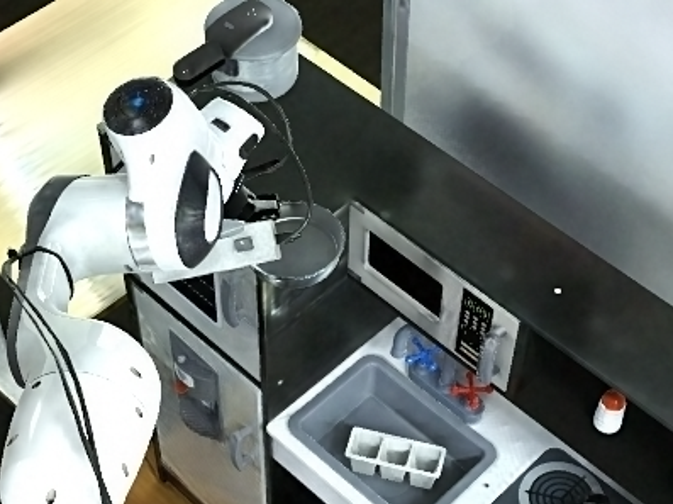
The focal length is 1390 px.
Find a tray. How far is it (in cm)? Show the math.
Location: (390, 455)
Edge pixels: (347, 446), (442, 469)
Size in pixels = √((442 − 347)² + (469 − 446)²) = 98 px
Actual size ≈ 13.7 cm
Distance from the camera = focal length × actual size ÷ size in pixels = 1390 × 13.7 ÷ 98 = 194.3 cm
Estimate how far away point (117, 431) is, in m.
1.077
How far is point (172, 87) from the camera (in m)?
1.293
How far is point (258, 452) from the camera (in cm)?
203.6
